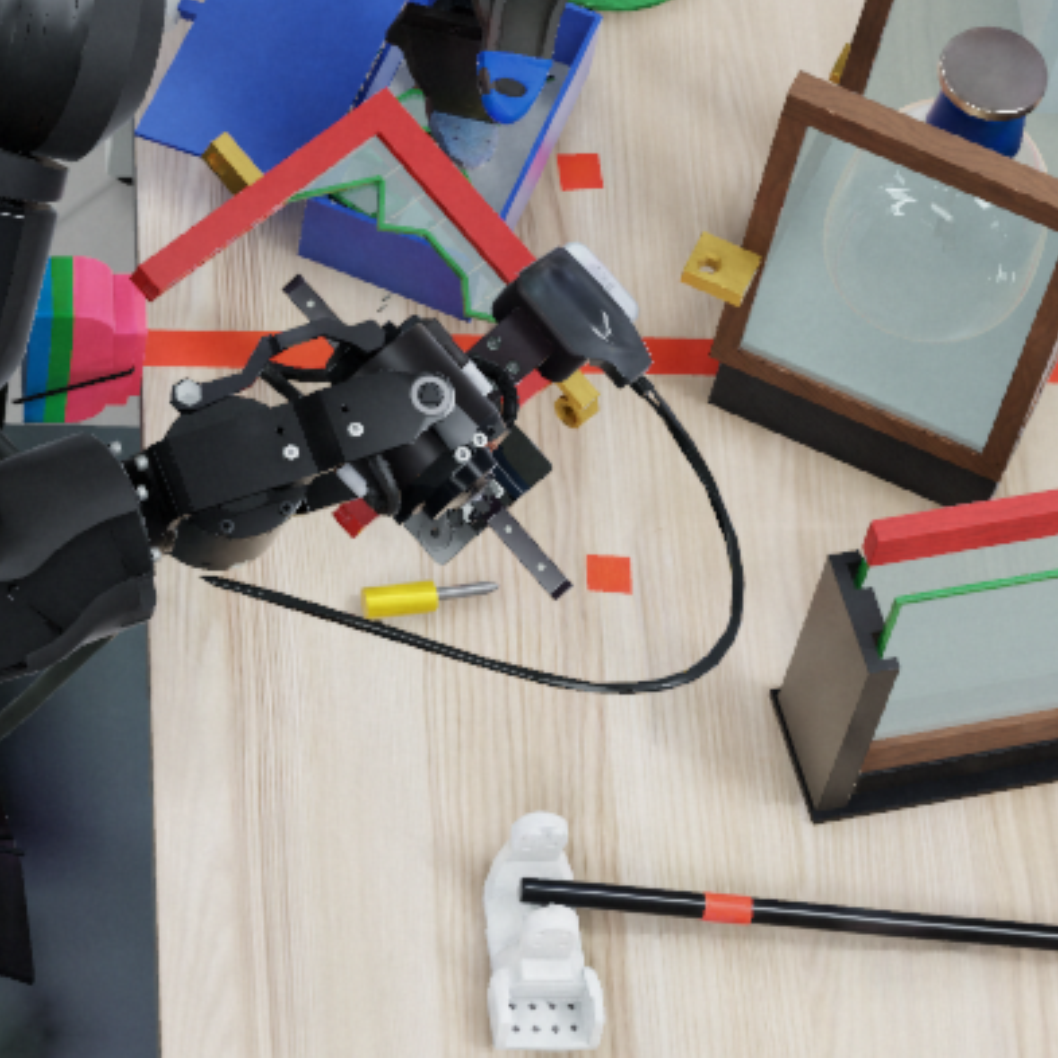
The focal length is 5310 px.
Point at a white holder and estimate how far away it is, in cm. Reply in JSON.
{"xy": [539, 1008], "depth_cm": 225.7}
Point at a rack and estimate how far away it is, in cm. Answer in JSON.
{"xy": [825, 693], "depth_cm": 226.9}
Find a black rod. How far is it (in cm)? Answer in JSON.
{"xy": [569, 892], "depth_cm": 225.3}
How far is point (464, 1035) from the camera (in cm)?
225.4
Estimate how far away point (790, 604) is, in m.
2.372
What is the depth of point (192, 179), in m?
2.487
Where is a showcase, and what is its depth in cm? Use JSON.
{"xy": [932, 335], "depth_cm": 230.1}
